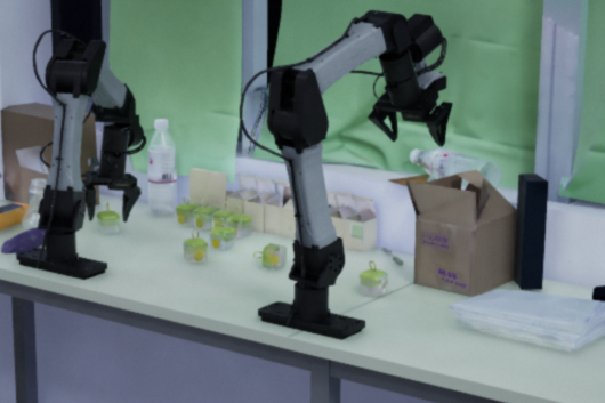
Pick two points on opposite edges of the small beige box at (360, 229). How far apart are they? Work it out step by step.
Real size ≈ 11.7 cm
Opposite edges: (360, 196), (360, 252)
Size in pixels = 252 - 196 = 56 px
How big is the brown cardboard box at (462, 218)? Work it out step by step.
Real size ≈ 25.0 cm
Opposite edges: (459, 172), (469, 296)
Size in pixels = √((469 - 459)² + (296 - 172)²) = 124 px
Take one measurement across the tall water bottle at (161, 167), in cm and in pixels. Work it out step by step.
Real size ≈ 19.3 cm
Opposite edges: (161, 129), (163, 214)
Size in pixels = √((163 - 161)² + (214 - 129)²) = 85 px
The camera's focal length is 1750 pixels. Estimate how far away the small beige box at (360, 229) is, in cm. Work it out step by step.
Depth = focal length × real size / size in pixels = 1750 × 11.7 / 56 = 365.6 cm
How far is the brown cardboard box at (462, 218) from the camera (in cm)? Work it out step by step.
Depth = focal length × real size / size in pixels = 1750 × 25.0 / 124 = 352.8 cm
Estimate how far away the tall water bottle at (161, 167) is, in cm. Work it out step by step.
Depth = focal length × real size / size in pixels = 1750 × 19.3 / 85 = 397.4 cm
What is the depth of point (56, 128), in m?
3.529
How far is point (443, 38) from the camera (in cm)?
318.8
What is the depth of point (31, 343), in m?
4.387
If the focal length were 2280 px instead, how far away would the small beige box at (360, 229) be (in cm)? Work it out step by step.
Depth = focal length × real size / size in pixels = 2280 × 11.7 / 56 = 476.4 cm
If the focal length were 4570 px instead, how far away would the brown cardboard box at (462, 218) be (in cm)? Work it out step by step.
Depth = focal length × real size / size in pixels = 4570 × 25.0 / 124 = 921.4 cm
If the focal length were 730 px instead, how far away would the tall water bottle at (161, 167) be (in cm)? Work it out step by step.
Depth = focal length × real size / size in pixels = 730 × 19.3 / 85 = 165.8 cm
